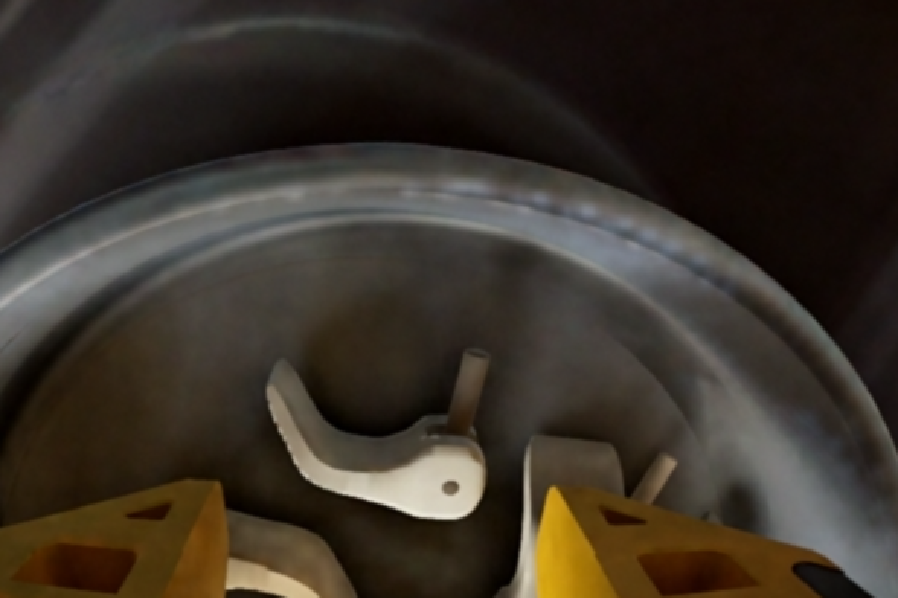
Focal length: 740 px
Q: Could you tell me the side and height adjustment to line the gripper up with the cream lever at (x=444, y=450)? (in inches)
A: 0.3 to the right, 0.1 up
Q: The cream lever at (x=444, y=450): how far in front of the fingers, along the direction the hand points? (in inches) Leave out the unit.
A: 0.3
